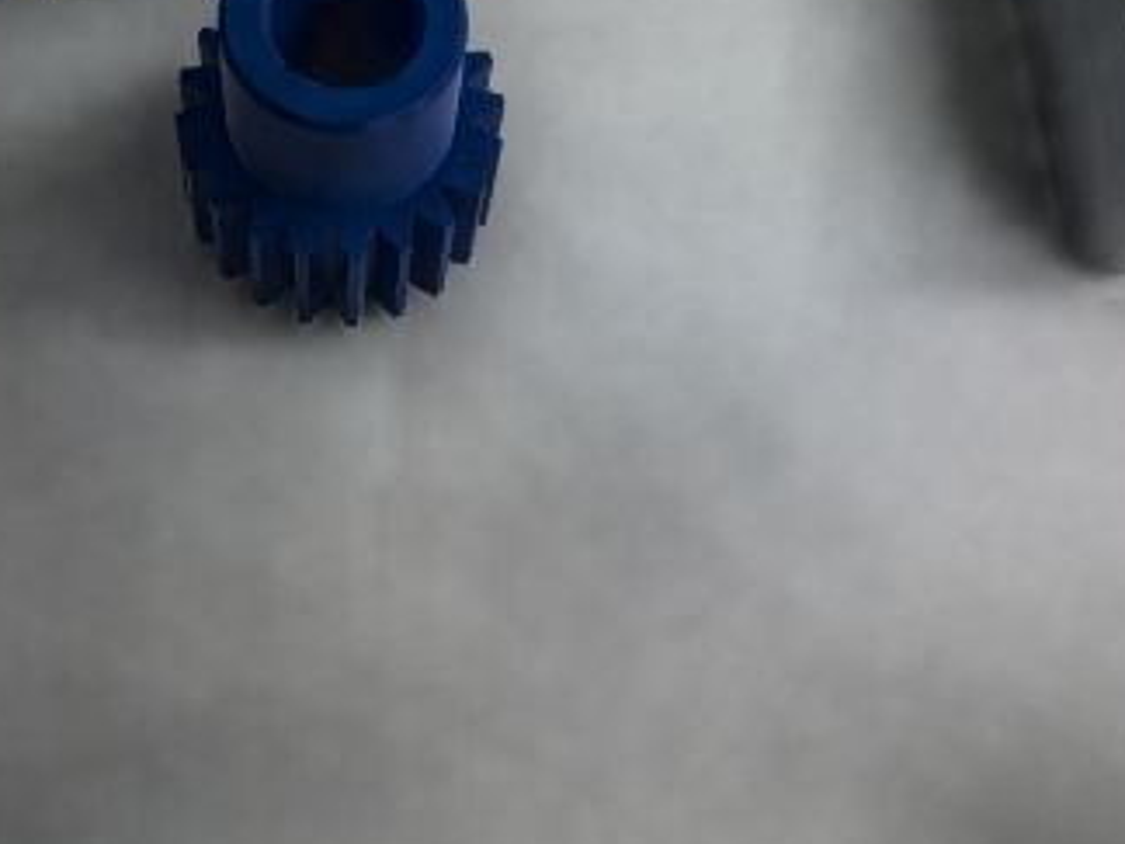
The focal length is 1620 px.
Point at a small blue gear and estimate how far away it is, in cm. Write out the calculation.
Location: (328, 39)
Edge pixels: (173, 119), (503, 119)
Apparent size = 503 - 173 = 330 px
Physical size ≈ 2.2 cm
Depth = focal length × physical size / apparent size = 1620 × 2.2 / 330 = 10.8 cm
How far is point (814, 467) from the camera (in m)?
0.116
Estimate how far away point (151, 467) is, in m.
0.113
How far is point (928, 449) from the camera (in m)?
0.116
